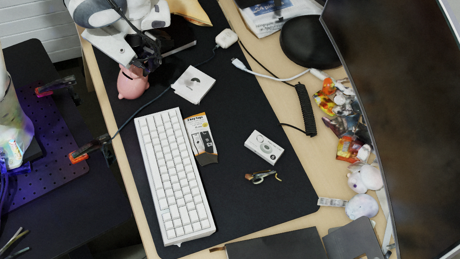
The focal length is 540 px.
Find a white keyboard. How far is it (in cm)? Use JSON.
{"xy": [161, 133], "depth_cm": 132.6}
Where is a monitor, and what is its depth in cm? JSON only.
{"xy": [402, 57], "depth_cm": 112.8}
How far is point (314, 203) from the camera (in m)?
1.266
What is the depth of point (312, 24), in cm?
154.1
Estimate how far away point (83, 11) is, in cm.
106.6
